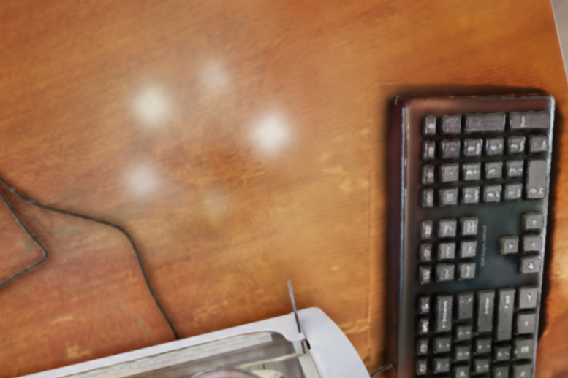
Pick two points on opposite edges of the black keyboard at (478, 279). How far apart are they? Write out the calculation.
Physical size ≈ 13.7 cm
Endpoints: (388, 279), (541, 280)
Size in pixels = √((541 - 388)² + (280 - 279)²) = 153 px
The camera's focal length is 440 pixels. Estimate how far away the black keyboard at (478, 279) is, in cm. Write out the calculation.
Distance from the camera = focal length × physical size / size in pixels = 440 × 13.7 / 153 = 39.4 cm
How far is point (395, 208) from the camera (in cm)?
37.2
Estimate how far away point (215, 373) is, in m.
0.154
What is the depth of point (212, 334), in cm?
36.5
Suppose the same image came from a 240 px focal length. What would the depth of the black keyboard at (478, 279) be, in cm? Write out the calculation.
Distance from the camera = focal length × physical size / size in pixels = 240 × 13.7 / 153 = 21.5 cm
